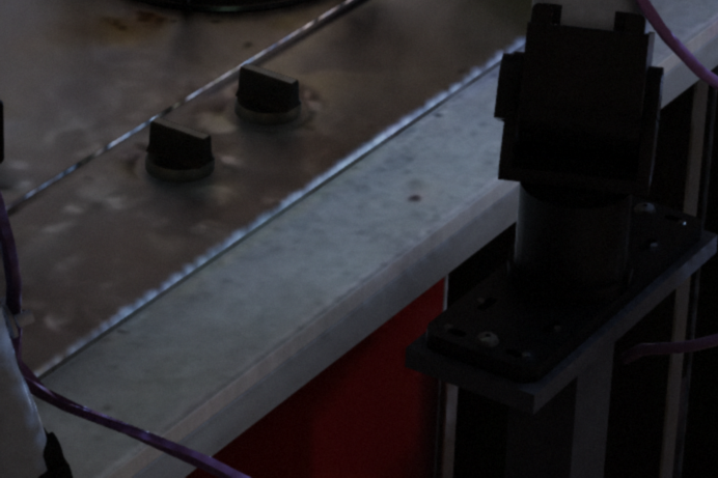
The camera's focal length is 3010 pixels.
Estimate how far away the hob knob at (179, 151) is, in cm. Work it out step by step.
Physical span ≈ 4.1 cm
Edges: (147, 147), (214, 156)
Span in the image = √((214 - 147)² + (156 - 147)²) = 68 px
Distance from the camera = focal length · physical span / span in the image = 3010 · 4.1 / 68 = 181.5 cm
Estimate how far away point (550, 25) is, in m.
1.619
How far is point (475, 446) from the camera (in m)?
2.335
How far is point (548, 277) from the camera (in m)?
1.640
